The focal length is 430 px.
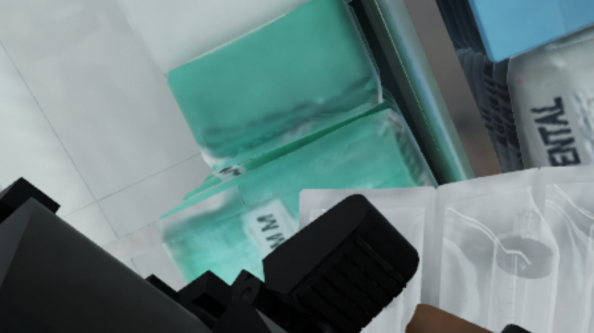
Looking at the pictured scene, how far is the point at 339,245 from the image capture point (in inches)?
3.93

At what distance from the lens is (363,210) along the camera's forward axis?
0.332ft

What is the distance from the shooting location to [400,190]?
144 millimetres

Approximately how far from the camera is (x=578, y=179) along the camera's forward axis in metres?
0.17

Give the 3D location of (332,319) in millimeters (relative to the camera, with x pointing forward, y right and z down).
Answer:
(104, 9, 35)

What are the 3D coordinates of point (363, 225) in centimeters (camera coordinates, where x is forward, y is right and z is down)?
(10.0, 1.6, 1.4)

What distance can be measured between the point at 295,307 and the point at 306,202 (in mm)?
44

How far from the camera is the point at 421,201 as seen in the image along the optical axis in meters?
0.15

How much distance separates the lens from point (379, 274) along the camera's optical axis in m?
0.10

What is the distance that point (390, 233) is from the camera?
0.10m

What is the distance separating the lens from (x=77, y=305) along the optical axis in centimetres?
3.3

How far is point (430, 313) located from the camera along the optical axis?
140 millimetres

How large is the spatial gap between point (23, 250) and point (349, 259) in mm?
75

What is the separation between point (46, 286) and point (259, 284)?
80mm

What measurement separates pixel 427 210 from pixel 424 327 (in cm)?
3.7

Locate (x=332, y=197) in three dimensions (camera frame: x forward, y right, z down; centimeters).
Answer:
(14.6, 1.3, 1.0)

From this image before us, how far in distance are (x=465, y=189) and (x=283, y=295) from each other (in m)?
0.08

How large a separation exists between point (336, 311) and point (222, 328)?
0.05m
